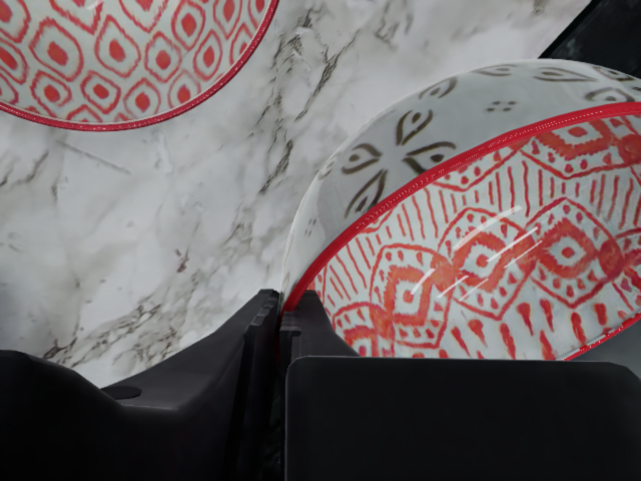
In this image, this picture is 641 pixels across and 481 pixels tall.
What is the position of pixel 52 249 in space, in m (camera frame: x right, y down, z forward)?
(-0.127, 0.004, 0.272)

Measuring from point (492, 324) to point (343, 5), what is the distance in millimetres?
143

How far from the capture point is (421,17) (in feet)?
0.821

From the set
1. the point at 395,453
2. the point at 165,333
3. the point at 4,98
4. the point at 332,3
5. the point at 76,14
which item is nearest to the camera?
the point at 395,453

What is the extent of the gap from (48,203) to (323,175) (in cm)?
17.9

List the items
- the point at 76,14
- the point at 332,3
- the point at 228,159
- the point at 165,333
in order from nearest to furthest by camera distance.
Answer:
1. the point at 76,14
2. the point at 332,3
3. the point at 228,159
4. the point at 165,333

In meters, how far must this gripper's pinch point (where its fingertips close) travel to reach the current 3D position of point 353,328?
0.046

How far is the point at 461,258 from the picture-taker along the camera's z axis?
19.6 centimetres

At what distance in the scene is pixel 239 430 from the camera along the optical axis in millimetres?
93

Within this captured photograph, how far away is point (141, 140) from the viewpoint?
0.253 meters

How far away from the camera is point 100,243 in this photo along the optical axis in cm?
27.7

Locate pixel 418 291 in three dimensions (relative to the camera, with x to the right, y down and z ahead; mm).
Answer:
(33, 17, 196)

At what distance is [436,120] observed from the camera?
109 mm

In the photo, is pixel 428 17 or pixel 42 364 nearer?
pixel 42 364

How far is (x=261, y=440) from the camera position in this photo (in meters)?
0.121

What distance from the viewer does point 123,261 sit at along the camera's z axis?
28.5cm

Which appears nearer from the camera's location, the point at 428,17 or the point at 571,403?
the point at 571,403

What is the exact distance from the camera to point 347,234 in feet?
0.350

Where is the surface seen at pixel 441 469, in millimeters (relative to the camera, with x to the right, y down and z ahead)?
(6, 12, 29)

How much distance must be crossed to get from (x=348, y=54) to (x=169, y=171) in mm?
96

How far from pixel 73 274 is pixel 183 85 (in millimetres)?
136

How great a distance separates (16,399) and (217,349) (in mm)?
66

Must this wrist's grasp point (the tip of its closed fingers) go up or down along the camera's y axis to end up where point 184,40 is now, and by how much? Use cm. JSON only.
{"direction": "up", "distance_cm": 8.0}

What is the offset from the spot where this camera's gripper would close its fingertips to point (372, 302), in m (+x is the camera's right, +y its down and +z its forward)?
(0.024, 0.011, 0.046)

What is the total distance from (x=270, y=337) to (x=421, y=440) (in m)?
0.096

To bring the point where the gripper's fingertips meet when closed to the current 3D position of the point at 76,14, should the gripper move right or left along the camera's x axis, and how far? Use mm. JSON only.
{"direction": "left", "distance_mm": 79}

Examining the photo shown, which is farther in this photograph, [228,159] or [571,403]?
[228,159]
